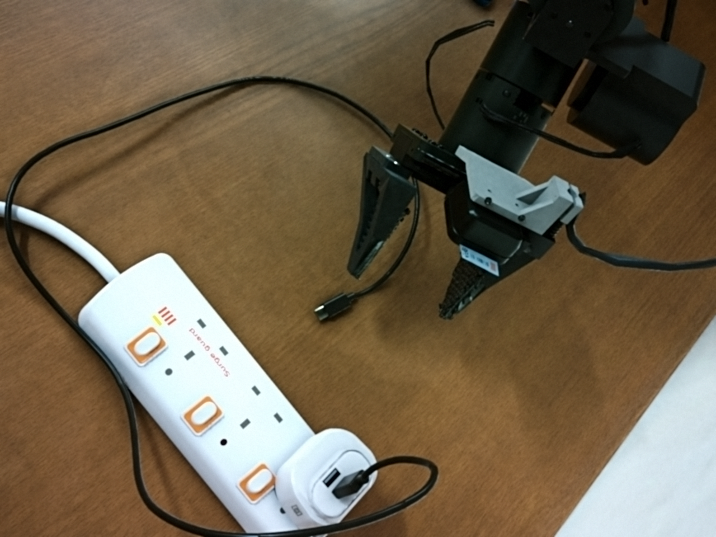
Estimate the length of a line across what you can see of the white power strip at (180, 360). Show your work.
Real span ≈ 15.5 cm
Edge pixels: (114, 279), (275, 477)
Span in the image = √((275 - 114)² + (477 - 279)²) = 255 px
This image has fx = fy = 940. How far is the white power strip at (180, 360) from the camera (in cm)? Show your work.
Distance = focal length · real span / span in the image = 940 · 15.5 / 255 = 57.1 cm
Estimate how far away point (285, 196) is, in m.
0.69
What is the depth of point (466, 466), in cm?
68.3
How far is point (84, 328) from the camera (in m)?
0.58
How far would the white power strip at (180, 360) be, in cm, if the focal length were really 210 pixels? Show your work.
Distance = focal length · real span / span in the image = 210 · 15.5 / 255 = 12.8 cm
